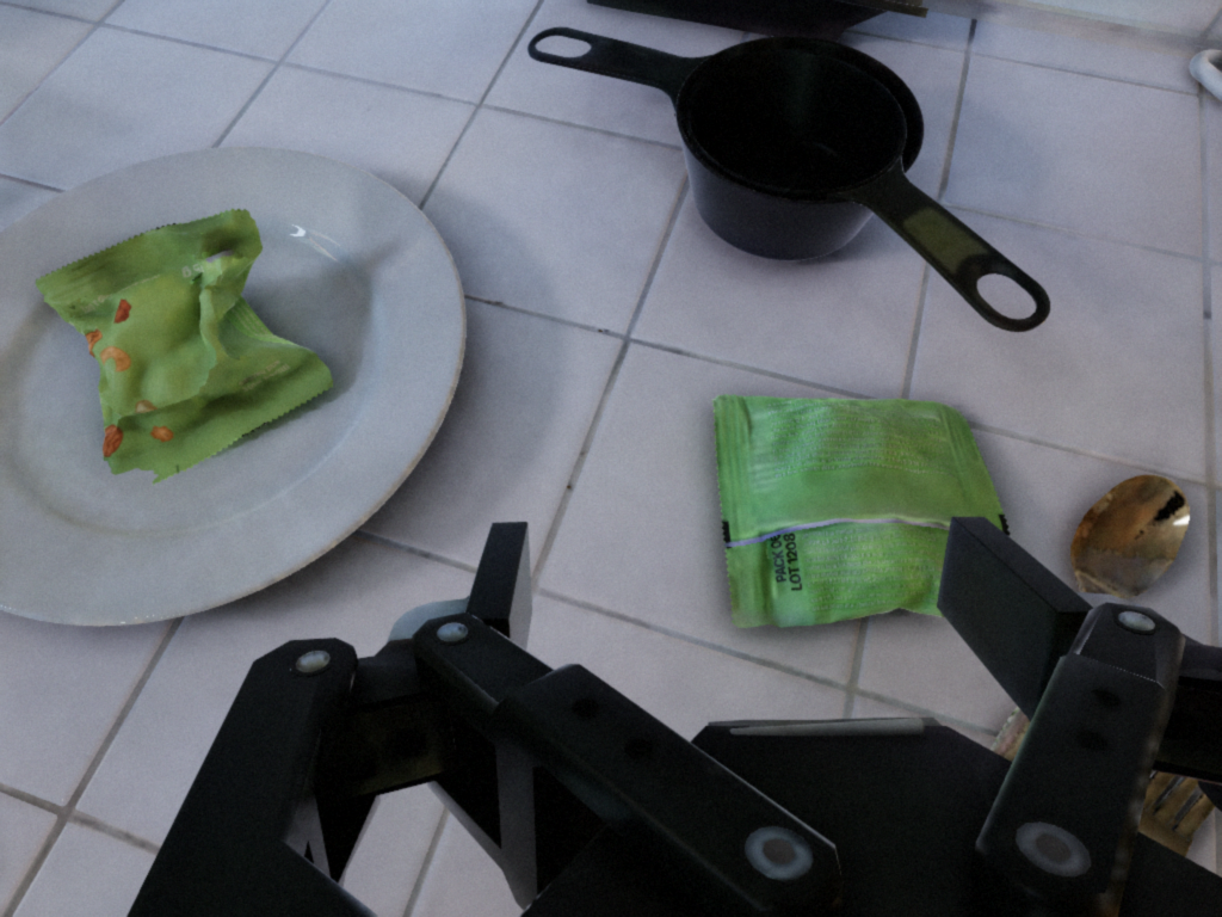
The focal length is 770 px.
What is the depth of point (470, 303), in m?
0.325
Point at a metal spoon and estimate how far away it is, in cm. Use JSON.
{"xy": [1121, 567], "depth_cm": 26.5}
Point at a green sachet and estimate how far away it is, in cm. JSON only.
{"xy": [855, 467], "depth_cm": 26.1}
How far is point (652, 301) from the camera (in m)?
0.324
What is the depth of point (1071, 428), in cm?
29.4
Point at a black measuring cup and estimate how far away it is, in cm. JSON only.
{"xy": [773, 219], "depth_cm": 29.7}
